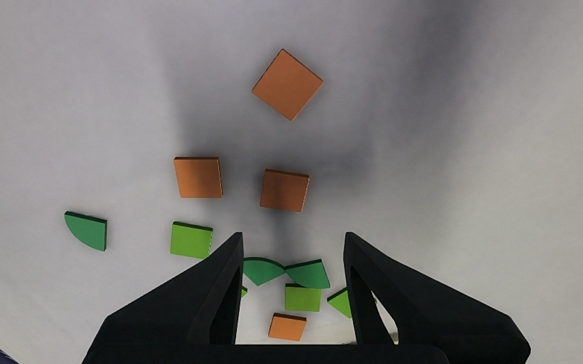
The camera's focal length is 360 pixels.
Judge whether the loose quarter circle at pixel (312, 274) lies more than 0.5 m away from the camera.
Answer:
No
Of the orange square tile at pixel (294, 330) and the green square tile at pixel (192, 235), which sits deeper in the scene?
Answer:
The farther one is the orange square tile.
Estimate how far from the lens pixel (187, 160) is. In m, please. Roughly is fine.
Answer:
I'd estimate 0.20 m.
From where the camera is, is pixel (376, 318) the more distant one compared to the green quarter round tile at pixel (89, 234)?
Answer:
No
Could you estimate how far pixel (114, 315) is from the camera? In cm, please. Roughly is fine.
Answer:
Around 7 cm.
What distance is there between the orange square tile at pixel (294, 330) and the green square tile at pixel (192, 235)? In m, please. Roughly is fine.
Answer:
My estimate is 0.12 m.
